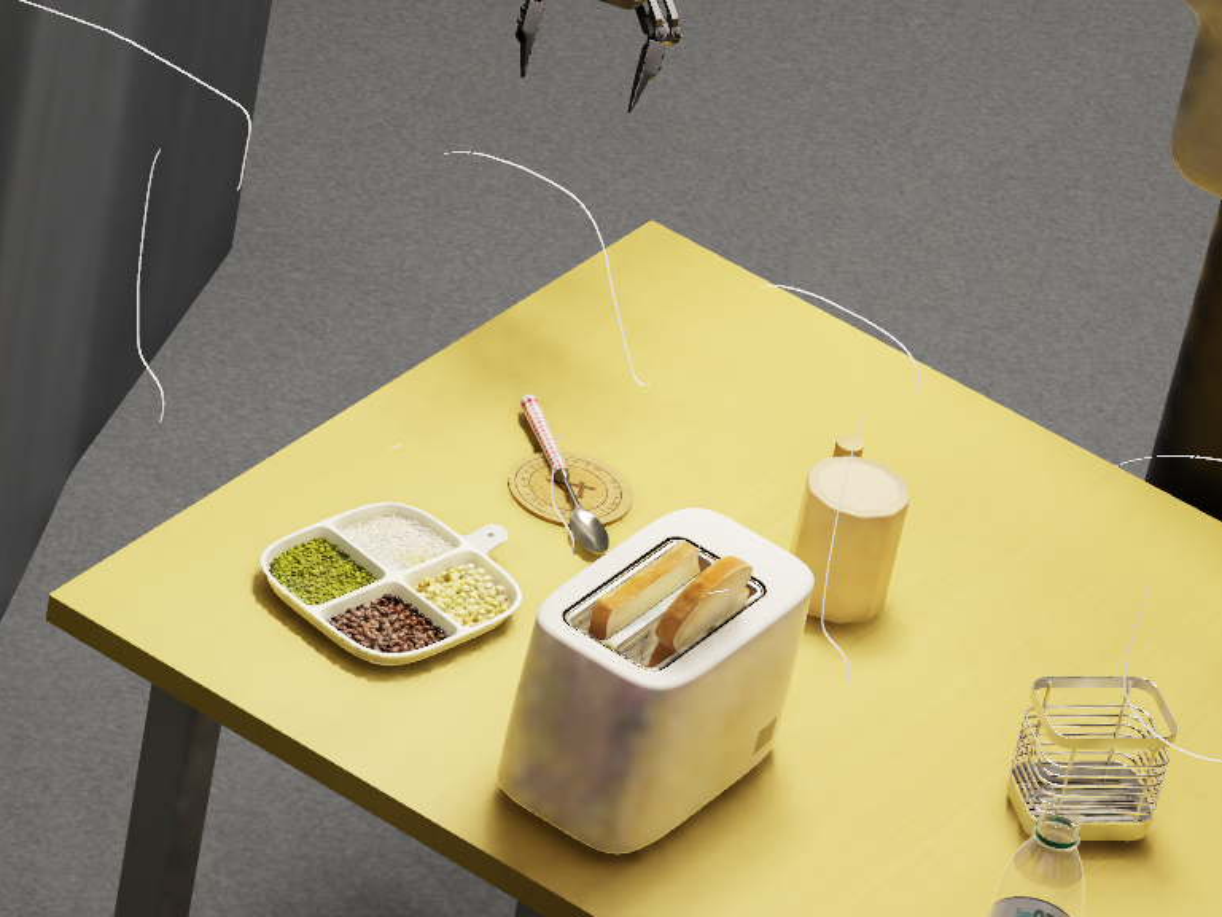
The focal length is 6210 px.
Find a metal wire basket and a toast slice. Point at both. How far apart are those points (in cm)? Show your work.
Metal wire basket: pixel (1120, 817), depth ≈ 465.9 cm
Toast slice: pixel (689, 612), depth ≈ 444.9 cm
Difference across the image ≈ 36.5 cm
Depth difference = 465.9 - 444.9 = 21.0 cm
Straight-line distance = √(difference across the image² + depth difference²) = √(36.5² + 21.0²) = 42.1 cm
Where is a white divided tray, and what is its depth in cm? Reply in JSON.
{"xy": [494, 535], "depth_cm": 479.9}
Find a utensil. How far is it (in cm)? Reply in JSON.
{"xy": [583, 530], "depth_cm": 485.4}
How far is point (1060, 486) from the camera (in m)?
5.026
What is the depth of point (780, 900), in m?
4.521
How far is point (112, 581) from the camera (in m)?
4.707
